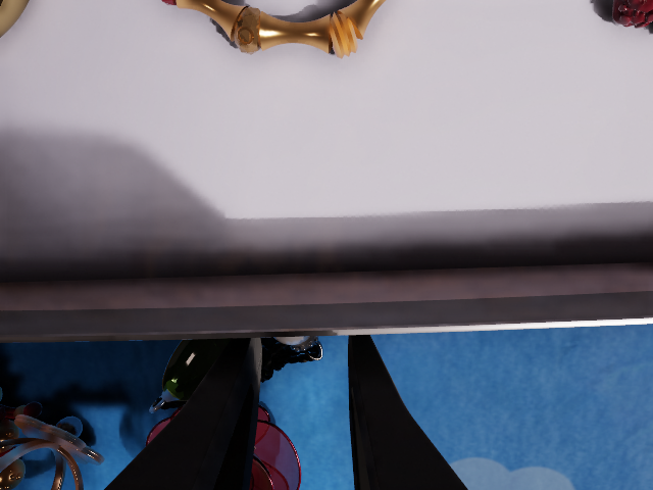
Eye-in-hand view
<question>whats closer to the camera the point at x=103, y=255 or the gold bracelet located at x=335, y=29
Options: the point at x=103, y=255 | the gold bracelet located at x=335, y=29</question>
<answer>the gold bracelet located at x=335, y=29</answer>
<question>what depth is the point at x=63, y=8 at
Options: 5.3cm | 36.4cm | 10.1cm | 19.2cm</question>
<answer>10.1cm</answer>
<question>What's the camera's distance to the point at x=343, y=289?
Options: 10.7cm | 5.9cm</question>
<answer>10.7cm</answer>
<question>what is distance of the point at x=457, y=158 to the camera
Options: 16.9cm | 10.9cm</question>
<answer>10.9cm</answer>
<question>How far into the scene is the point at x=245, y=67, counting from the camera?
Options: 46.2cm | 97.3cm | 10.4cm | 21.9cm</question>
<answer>10.4cm</answer>
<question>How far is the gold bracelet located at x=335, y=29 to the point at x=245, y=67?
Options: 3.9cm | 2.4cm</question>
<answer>2.4cm</answer>
